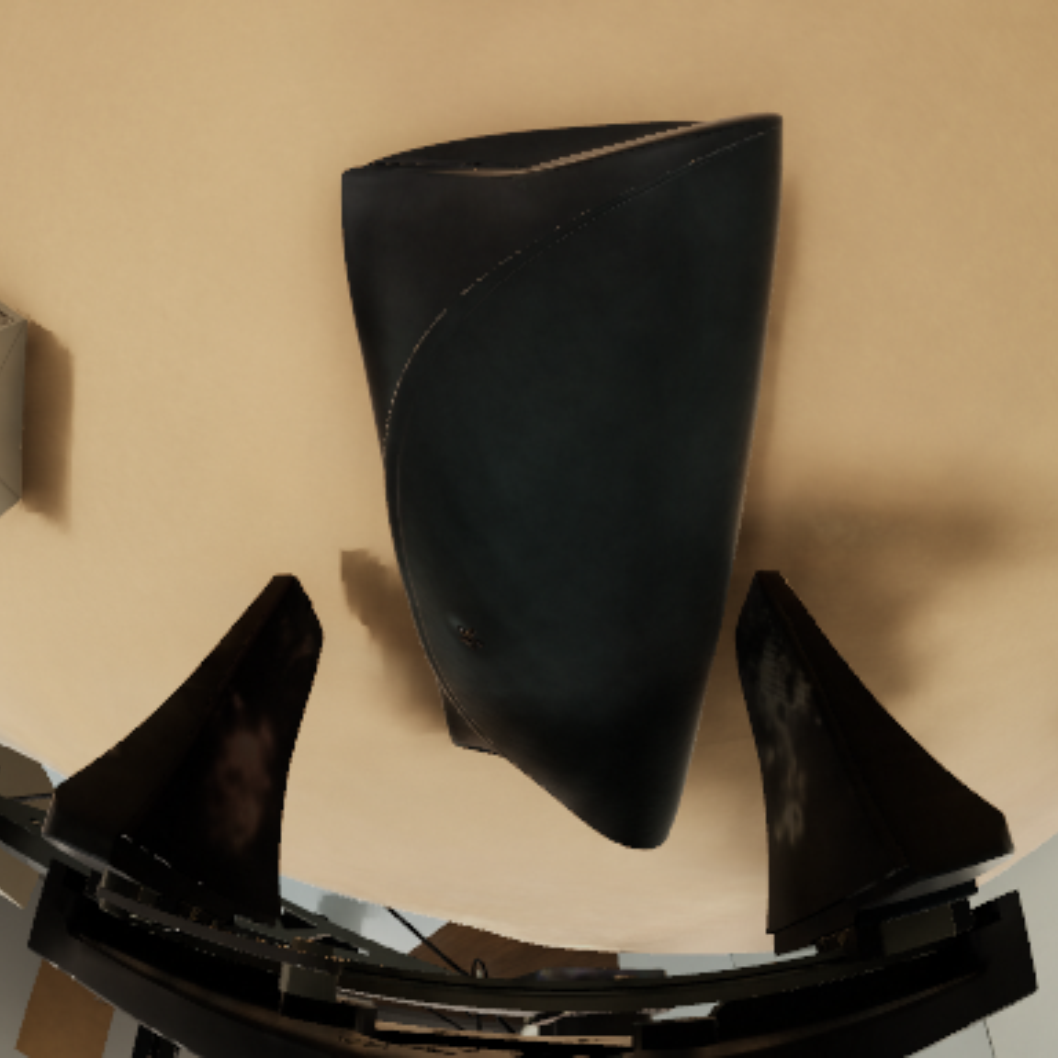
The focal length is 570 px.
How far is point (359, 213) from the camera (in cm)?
8.5
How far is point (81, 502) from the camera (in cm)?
12.2
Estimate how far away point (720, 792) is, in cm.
19.6
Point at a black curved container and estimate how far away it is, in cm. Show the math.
Pixel: (574, 613)
Endpoints: (385, 482), (746, 482)
Size in the image = 746 - 385 = 361 px
Real size ≈ 5.9 cm
Distance from the camera = focal length × real size / size in the image = 570 × 5.9 / 361 = 9.3 cm
